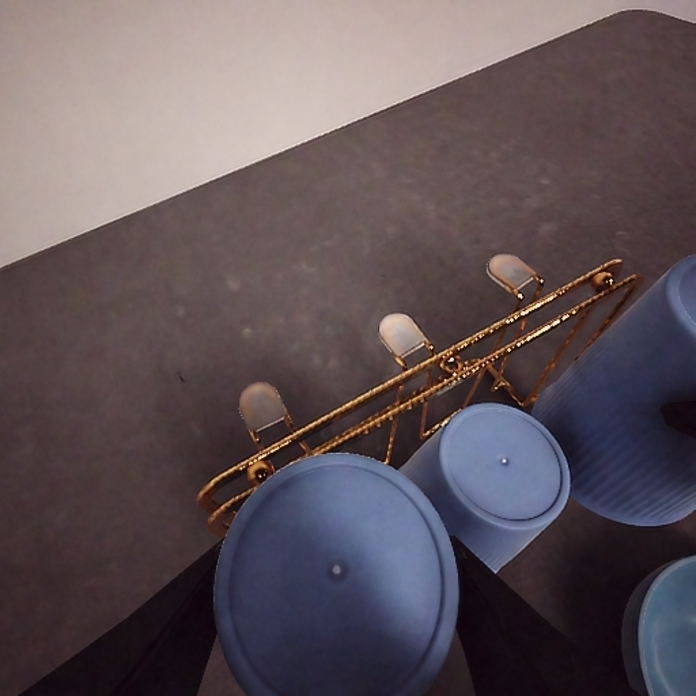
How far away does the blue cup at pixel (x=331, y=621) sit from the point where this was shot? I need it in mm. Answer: 85 millimeters.
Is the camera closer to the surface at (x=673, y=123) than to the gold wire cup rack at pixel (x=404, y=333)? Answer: Nope.
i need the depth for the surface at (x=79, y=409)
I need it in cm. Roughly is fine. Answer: 37 centimeters.
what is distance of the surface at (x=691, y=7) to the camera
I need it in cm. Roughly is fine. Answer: 90 centimeters.
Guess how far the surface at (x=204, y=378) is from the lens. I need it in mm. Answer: 375 millimeters.
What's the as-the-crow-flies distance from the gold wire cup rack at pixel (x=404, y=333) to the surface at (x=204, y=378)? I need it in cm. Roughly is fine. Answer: 24 centimeters.
